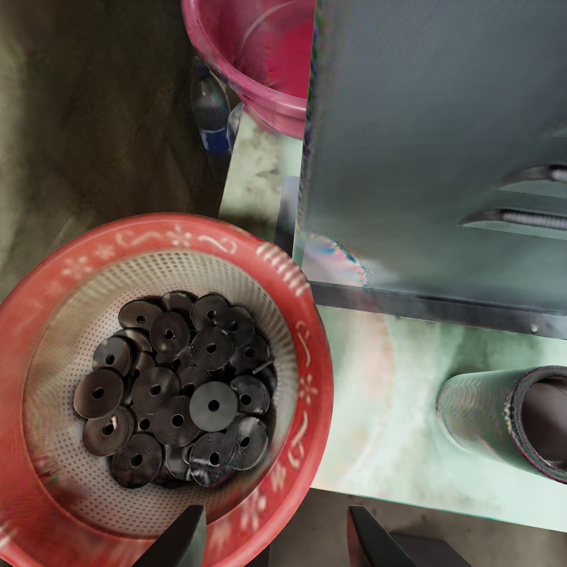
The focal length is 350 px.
What translation, sideways and vertical only, points the jaws at the dark round disc seen at column 219, row 338 in centimeters? Digits only. Count right and down as positive.
[-4.3, -0.4]
Please find the distance between point column 354, row 41 and the gripper's fingertips. Report lengths in centimeters. Digits only.
13.1
Is point column 178, row 353 on the left or right of the gripper as seen in the photo?
left
Along the approach direction, how far must the gripper still advance to reach the dark round disc seen at column 219, row 338 in centimeters? Digits only.
15.4
How far must the end effector move forward until its tips are level with point column 178, row 353 in centimeters? Digits only.
14.7
